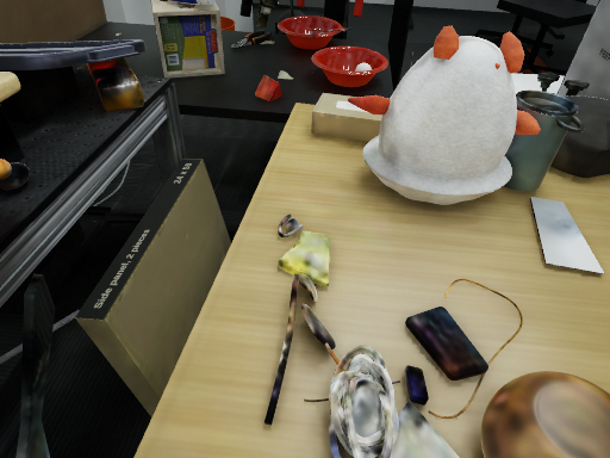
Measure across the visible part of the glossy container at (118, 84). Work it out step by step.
Actual size ≈ 6.3 cm
Opposite edges: (96, 89), (137, 80)
Size in pixels = √((137 - 96)² + (89 - 80)²) = 42 px
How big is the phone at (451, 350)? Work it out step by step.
Actual size ≈ 7.8 cm
Opposite edges: (422, 312), (471, 376)
Size in pixels = √((471 - 422)² + (376 - 312)²) = 81 px
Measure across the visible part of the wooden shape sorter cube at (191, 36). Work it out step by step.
Actual size ≈ 13.8 cm
Opposite edges: (157, 39), (221, 34)
Size in pixels = √((221 - 157)² + (39 - 34)²) = 64 px
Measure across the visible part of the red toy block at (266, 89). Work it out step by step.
Actual size ≈ 5.1 cm
Opposite edges: (258, 84), (279, 96)
Size in pixels = √((279 - 258)² + (96 - 84)²) = 24 px
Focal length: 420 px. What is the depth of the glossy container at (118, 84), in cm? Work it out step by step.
Distance = focal length × actual size / size in pixels = 420 × 6.3 / 42 = 63.0 cm
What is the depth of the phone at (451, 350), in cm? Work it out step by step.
Distance = focal length × actual size / size in pixels = 420 × 7.8 / 81 = 40.4 cm
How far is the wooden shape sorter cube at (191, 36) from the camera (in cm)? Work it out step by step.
Distance = focal length × actual size / size in pixels = 420 × 13.8 / 64 = 90.6 cm
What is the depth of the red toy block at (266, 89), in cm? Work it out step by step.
Distance = focal length × actual size / size in pixels = 420 × 5.1 / 24 = 89.2 cm
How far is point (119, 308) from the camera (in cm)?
59.3
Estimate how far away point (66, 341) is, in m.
1.285
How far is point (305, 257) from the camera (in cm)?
50.7
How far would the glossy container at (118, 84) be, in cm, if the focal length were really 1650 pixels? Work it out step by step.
Distance = focal length × actual size / size in pixels = 1650 × 6.3 / 42 = 247.5 cm
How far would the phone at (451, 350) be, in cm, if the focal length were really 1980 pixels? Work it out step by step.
Distance = focal length × actual size / size in pixels = 1980 × 7.8 / 81 = 190.7 cm
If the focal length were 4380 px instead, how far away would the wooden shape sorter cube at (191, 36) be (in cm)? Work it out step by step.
Distance = focal length × actual size / size in pixels = 4380 × 13.8 / 64 = 944.4 cm
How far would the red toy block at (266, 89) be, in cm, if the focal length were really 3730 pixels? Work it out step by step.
Distance = focal length × actual size / size in pixels = 3730 × 5.1 / 24 = 792.6 cm
